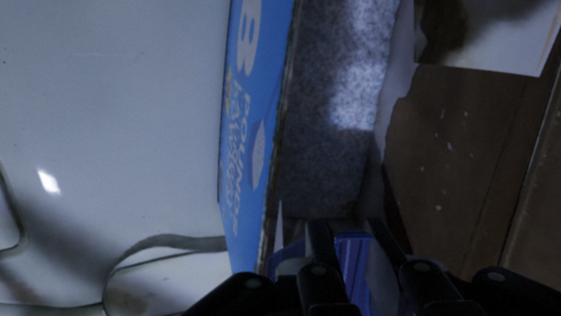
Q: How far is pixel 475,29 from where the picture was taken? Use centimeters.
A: 22.7 cm
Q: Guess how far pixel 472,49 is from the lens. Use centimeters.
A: 23.0 cm
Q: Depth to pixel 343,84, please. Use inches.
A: 18.0 in
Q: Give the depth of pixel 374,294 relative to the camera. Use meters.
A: 0.149 m
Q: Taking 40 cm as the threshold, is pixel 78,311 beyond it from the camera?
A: yes
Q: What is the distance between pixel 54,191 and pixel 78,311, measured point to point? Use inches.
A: 6.4 in
